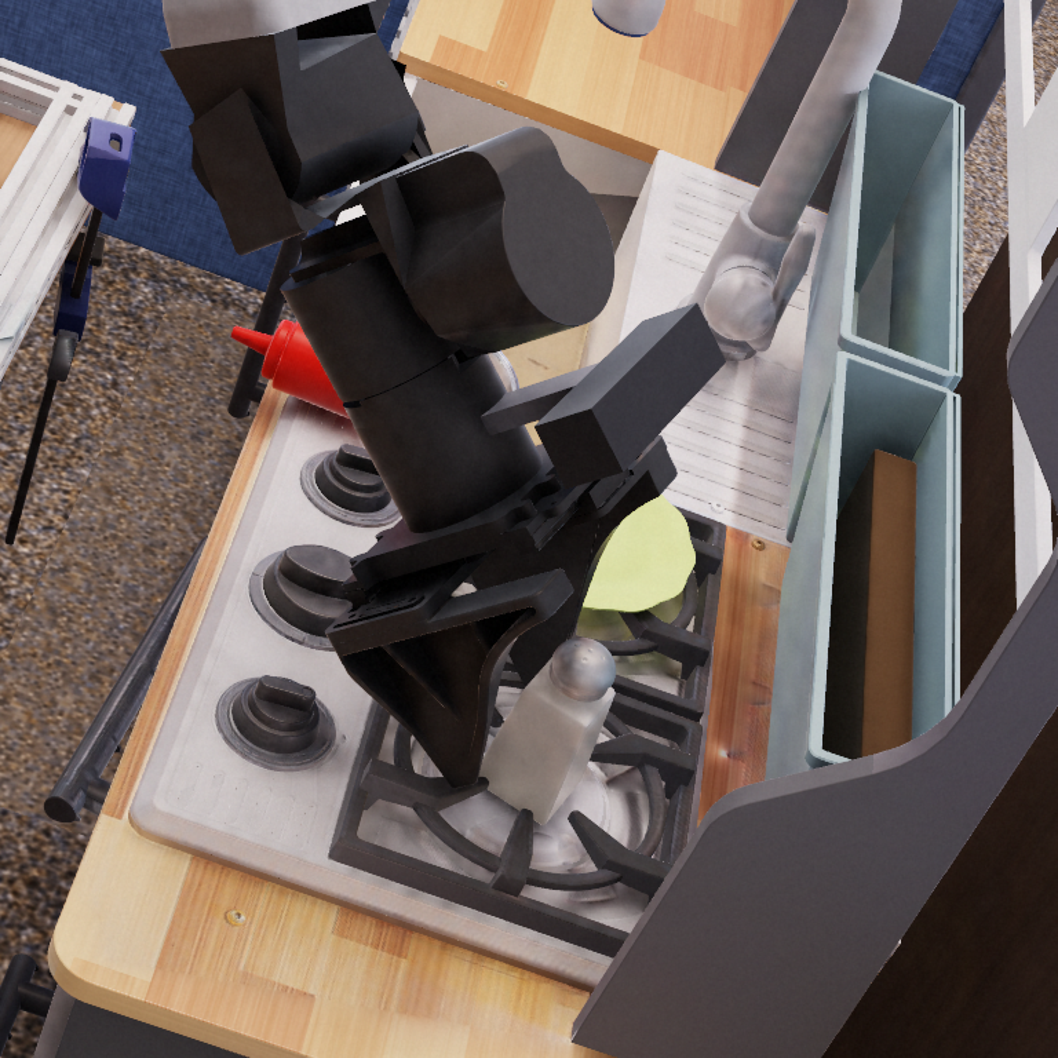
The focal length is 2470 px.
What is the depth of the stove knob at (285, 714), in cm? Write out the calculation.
True size ≈ 3.5 cm
Edges: (231, 714), (319, 714)
Size in pixels = 319 − 231 = 88 px
Distance = focal length × true size / size in pixels = 2470 × 3.5 / 88 = 98.2 cm
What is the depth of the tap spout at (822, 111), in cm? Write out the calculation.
True size ≈ 2.6 cm
Edges: (801, 101), (848, 123)
Size in pixels = √((848 − 801)² + (123 − 101)²) = 52 px
Distance = focal length × true size / size in pixels = 2470 × 2.6 / 52 = 123.5 cm
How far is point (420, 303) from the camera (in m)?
0.860
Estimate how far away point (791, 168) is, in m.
1.245
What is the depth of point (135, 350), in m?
2.006
